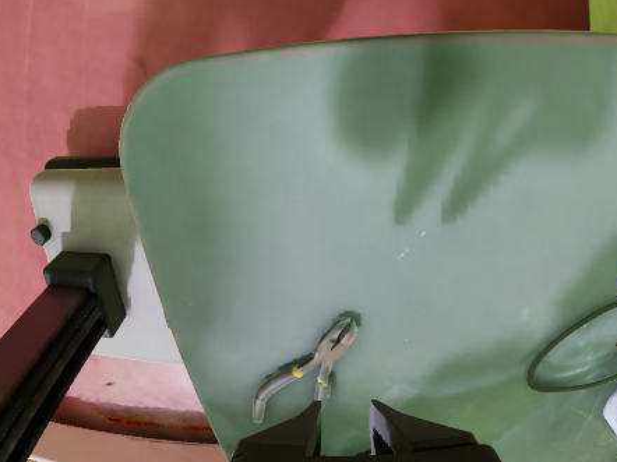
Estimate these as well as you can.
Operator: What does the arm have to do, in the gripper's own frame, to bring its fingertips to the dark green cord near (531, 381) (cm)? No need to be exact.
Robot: right 14cm / down 4cm / forward 8cm
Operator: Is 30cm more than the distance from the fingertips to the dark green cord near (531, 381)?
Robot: yep
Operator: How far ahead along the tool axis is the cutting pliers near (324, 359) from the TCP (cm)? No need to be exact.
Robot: about 7cm
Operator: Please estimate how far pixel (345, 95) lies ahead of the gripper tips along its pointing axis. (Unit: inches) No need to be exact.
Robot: about 1in
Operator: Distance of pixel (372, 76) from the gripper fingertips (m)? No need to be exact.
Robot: about 0.15m
